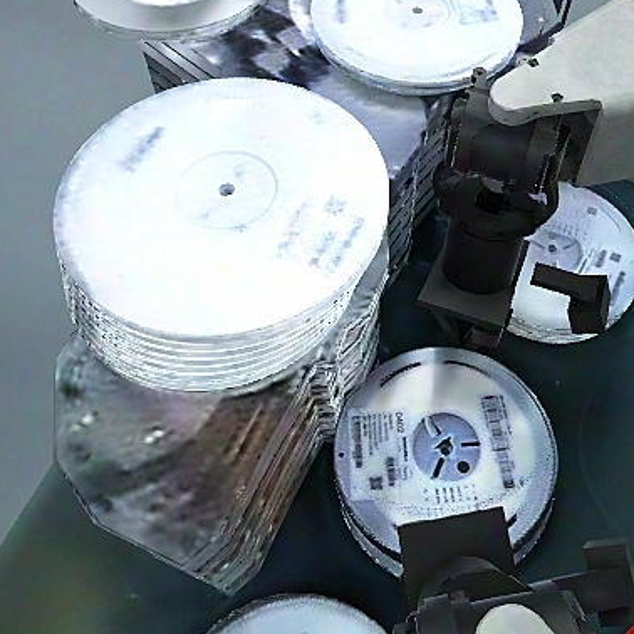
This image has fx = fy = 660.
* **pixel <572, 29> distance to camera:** 377 mm
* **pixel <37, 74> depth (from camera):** 1834 mm
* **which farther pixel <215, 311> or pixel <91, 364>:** Pixel <91, 364>
